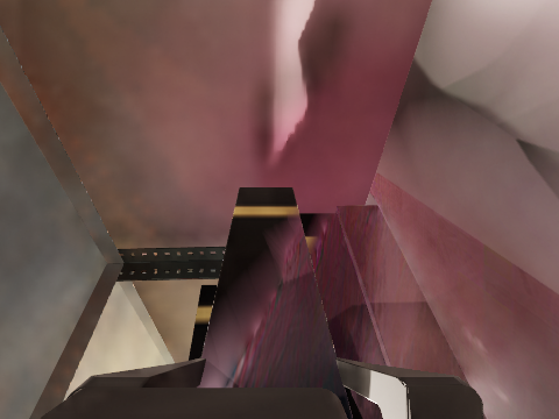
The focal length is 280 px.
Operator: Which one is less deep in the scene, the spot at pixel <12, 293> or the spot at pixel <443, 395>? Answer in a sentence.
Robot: Of the spot at pixel <12, 293> and the spot at pixel <443, 395>, the one in front from the camera's view is the spot at pixel <443, 395>.
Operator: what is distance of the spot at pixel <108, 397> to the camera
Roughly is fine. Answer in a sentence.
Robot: The distance between the lens and the spot at pixel <108, 397> is 7 cm.
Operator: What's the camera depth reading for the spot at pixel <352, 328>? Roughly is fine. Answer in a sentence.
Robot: The z-distance from the camera to the spot at pixel <352, 328> is 26 cm.
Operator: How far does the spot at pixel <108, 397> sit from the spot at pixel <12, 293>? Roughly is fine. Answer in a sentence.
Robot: A straight line from the spot at pixel <12, 293> to the spot at pixel <108, 397> would be 36 cm long.
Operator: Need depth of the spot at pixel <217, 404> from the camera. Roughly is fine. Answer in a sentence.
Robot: The distance between the lens and the spot at pixel <217, 404> is 7 cm.
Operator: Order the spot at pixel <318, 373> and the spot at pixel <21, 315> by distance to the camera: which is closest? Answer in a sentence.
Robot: In the comparison between the spot at pixel <318, 373> and the spot at pixel <21, 315>, the closer to the camera is the spot at pixel <318, 373>.
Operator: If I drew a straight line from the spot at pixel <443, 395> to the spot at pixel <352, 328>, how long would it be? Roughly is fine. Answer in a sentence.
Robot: The 3D distance between the spot at pixel <443, 395> and the spot at pixel <352, 328> comes to 20 cm.
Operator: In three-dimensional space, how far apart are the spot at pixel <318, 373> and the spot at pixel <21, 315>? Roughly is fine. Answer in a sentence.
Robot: The straight-line distance between the spot at pixel <318, 373> and the spot at pixel <21, 315> is 38 cm.
